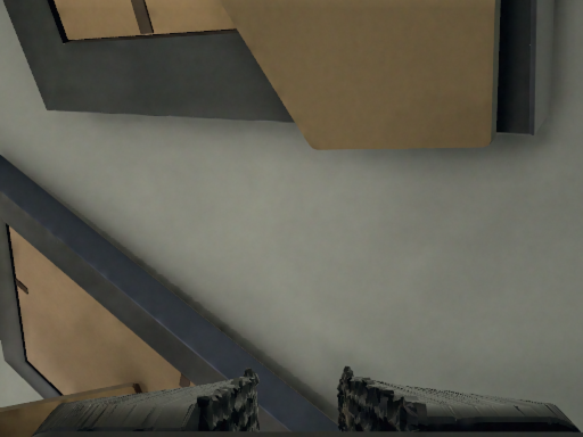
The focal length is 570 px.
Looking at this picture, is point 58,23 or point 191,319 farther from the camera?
point 191,319

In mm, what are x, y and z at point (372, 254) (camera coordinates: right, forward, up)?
(21, 148, -9)

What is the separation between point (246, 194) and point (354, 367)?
63mm

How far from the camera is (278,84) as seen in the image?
11.3 cm

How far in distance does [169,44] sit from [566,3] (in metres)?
0.084

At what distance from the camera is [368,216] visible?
14.3 cm

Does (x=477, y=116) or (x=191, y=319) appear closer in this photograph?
(x=477, y=116)

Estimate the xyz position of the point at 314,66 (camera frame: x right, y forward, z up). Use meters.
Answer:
(0.004, 0.106, 0.028)

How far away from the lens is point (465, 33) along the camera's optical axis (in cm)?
8.7

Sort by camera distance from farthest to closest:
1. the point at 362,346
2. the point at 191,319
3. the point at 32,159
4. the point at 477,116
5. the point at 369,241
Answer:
1. the point at 32,159
2. the point at 191,319
3. the point at 362,346
4. the point at 369,241
5. the point at 477,116

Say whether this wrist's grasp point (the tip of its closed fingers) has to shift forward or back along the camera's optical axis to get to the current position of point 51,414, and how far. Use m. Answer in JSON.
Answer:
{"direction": "back", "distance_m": 0.074}

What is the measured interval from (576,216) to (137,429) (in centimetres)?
9.1

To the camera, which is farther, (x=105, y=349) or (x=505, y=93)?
(x=105, y=349)

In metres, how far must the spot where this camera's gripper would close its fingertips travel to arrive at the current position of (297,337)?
0.038

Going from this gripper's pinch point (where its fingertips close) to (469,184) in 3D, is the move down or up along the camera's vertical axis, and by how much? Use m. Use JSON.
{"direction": "up", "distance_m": 0.054}

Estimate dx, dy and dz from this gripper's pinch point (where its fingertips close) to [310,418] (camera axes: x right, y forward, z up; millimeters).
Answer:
(4, 34, -16)

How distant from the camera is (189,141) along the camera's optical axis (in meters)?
0.167

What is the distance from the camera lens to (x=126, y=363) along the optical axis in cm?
23.0

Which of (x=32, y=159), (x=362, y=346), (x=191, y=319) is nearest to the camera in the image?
(x=362, y=346)

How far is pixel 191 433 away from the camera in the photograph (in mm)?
67

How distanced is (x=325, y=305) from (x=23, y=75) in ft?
0.431

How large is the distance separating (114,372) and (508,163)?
0.623 ft

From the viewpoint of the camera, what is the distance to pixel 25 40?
0.541ft

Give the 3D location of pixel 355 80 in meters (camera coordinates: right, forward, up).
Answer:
(0.011, 0.102, 0.025)

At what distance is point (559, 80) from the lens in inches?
4.03

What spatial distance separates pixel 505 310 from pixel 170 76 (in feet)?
0.319

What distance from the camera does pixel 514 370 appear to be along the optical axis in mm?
141
